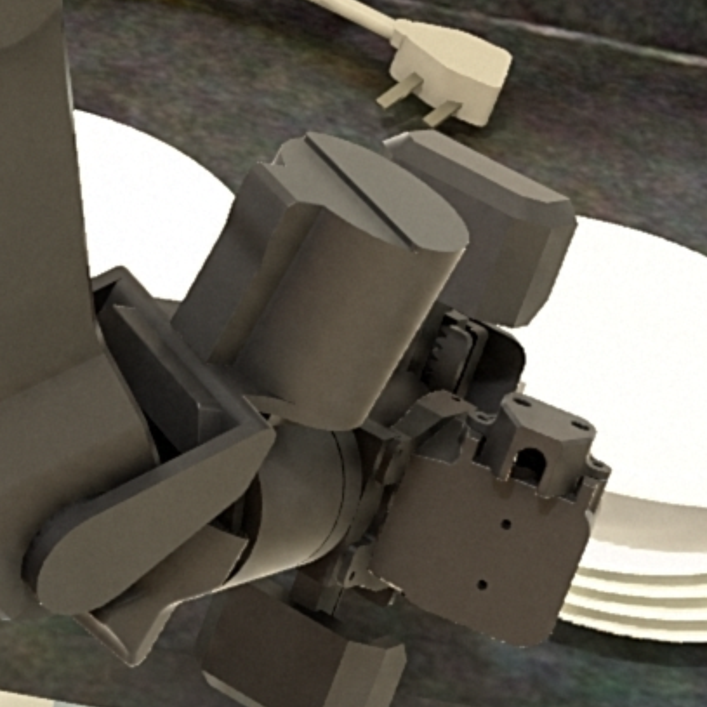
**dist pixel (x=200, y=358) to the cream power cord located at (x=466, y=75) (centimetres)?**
47.4 centimeters

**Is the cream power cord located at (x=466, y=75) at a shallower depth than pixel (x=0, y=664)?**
nope

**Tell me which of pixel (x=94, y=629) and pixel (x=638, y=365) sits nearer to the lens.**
pixel (x=94, y=629)

